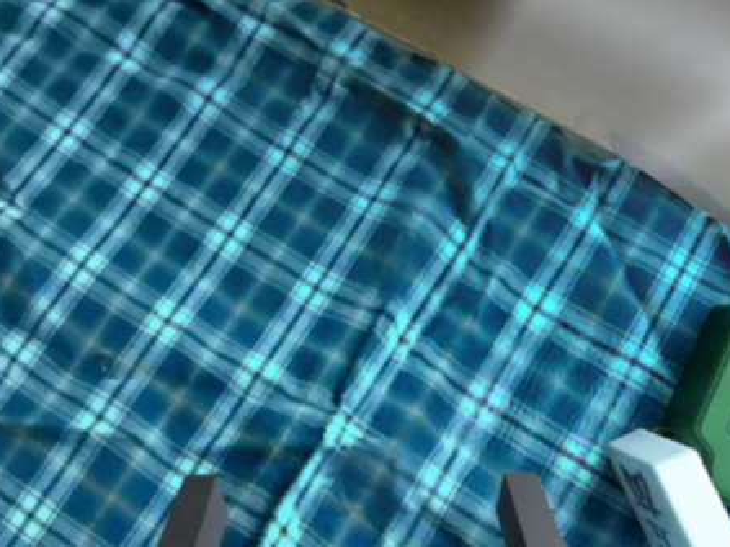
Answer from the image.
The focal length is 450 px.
Prompt: From the camera, how far is the spot at pixel (551,351)? [mm] Just the number.
Response: 165

Prompt: does the camera sit more than 300 millimetres from the spot at pixel (216,216)
Response: No

Prompt: Camera distance of the spot at pixel (213,301)? [mm] Just the number.
Response: 165

